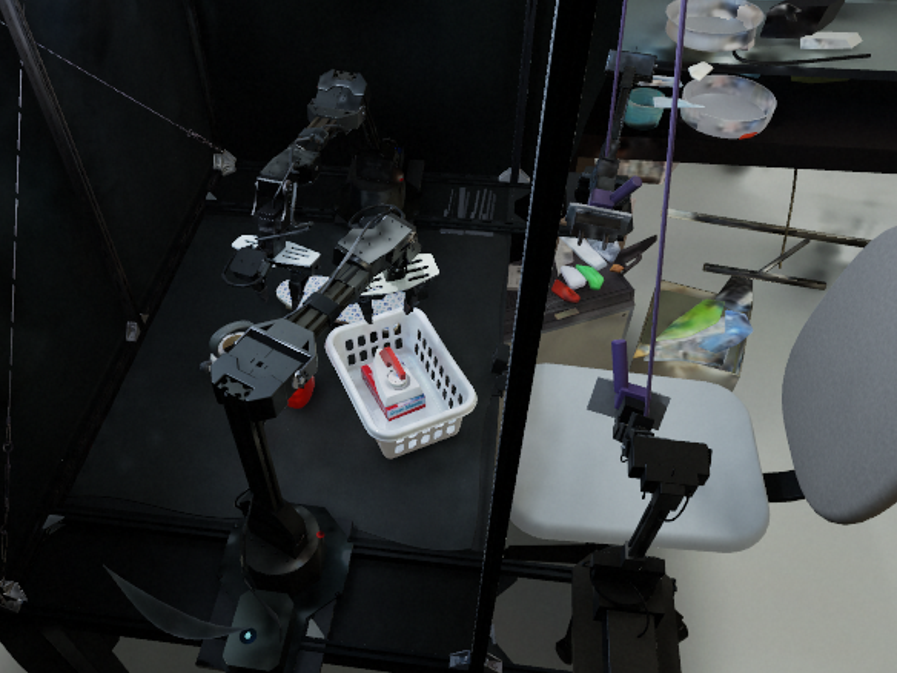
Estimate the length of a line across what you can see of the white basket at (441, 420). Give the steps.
Physical size ≈ 20.2 cm
Opposite edges: (353, 403), (449, 353)
Apparent size = √((449 - 353)² + (403 - 353)²) = 108 px
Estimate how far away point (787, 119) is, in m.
2.081
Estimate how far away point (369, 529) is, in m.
1.290
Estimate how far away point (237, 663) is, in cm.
108.3
